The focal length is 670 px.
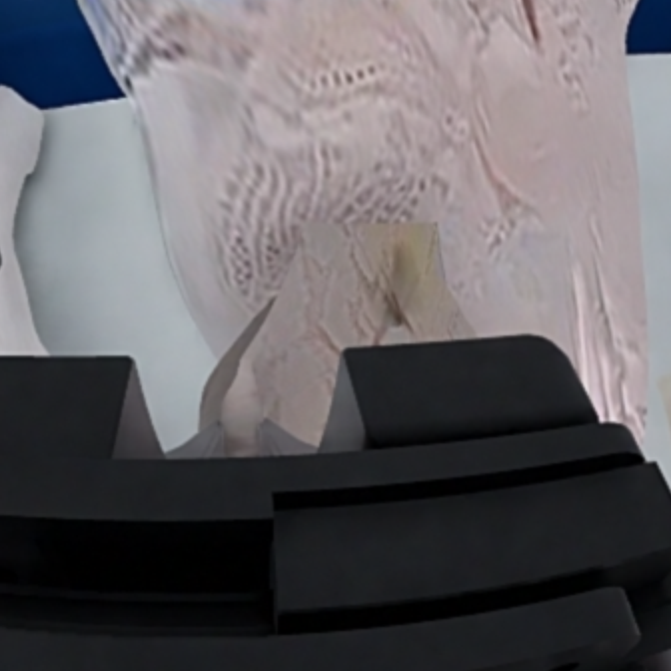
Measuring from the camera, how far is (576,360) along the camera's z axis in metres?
0.281

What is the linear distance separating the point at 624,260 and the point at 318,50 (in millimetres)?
167

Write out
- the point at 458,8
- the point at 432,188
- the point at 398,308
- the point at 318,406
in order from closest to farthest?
the point at 318,406 < the point at 398,308 < the point at 432,188 < the point at 458,8

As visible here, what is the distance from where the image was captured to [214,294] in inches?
10.65

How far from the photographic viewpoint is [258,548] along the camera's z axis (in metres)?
0.048

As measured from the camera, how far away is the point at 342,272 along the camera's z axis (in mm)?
191

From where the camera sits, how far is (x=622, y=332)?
0.285 m

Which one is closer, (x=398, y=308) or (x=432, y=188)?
(x=398, y=308)

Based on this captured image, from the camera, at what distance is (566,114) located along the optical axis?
0.304 meters

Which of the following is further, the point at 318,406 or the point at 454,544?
the point at 318,406

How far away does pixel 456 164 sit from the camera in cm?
27.4

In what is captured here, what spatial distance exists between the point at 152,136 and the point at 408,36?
0.121 meters

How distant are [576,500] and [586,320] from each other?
257 mm

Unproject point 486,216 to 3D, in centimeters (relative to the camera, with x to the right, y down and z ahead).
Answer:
(6.5, -4.9, 28.1)

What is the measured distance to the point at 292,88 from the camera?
9.92 inches

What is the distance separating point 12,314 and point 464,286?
0.599 feet

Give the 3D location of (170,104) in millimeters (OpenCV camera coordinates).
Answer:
(-73, -103, 282)

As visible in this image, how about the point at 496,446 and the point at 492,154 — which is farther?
the point at 492,154

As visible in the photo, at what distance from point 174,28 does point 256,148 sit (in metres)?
0.099

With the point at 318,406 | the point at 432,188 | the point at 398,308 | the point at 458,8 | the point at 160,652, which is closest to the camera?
the point at 160,652

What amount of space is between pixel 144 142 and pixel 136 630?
0.890 feet

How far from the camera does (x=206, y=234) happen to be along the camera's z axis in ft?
0.870

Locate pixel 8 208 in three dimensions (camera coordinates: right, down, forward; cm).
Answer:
(-14.3, -5.3, 26.8)
